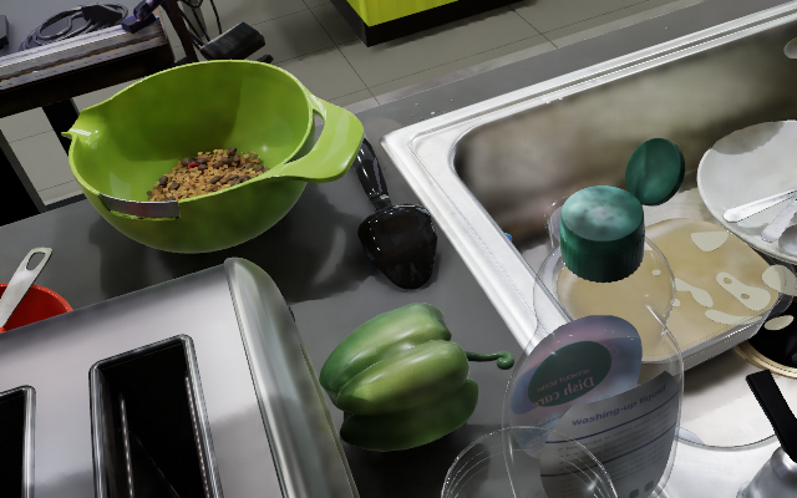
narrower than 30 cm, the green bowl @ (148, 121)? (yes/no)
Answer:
yes
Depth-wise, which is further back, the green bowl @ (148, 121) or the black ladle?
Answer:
green bowl
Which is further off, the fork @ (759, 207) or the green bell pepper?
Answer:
fork
